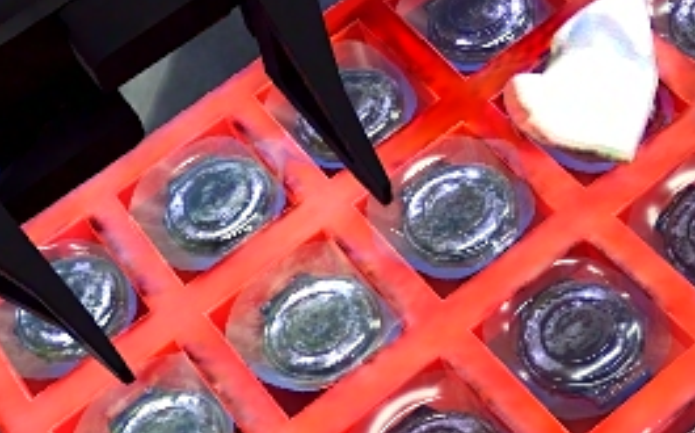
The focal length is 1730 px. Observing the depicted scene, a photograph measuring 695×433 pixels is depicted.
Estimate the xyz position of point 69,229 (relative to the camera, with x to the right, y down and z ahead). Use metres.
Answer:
(-0.115, 0.005, 0.731)

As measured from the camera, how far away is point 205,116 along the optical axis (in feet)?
2.446

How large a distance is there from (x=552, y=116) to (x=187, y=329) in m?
0.166

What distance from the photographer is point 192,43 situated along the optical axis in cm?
124.1

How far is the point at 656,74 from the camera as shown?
2.239 feet

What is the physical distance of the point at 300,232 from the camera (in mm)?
694

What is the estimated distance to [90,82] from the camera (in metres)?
0.554

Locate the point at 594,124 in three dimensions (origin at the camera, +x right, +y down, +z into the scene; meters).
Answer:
(0.098, -0.036, 0.679)

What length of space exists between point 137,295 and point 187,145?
0.069 m

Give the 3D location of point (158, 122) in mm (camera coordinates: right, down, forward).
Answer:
(-135, -68, 1248)

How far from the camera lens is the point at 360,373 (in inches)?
25.46

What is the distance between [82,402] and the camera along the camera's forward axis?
67.5 centimetres

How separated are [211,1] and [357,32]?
0.803 ft

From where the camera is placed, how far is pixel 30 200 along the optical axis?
1.804 ft

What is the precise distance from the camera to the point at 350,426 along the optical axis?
2.086 ft
